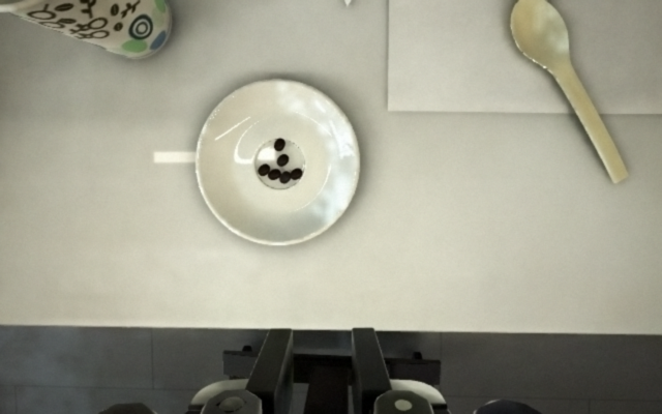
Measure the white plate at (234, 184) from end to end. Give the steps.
Real span ≈ 12.0 cm
Edges: (277, 78), (277, 245)
Span in pixels = 245 − 78 = 167 px
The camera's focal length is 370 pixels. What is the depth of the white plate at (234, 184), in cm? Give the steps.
Depth = focal length × real span ÷ span in pixels = 370 × 12.0 ÷ 167 = 26.6 cm
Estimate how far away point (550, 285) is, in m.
0.281
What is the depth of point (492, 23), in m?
0.270
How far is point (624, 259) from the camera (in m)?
0.277
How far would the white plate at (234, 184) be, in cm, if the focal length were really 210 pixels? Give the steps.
Depth = focal length × real span ÷ span in pixels = 210 × 12.0 ÷ 167 = 15.1 cm
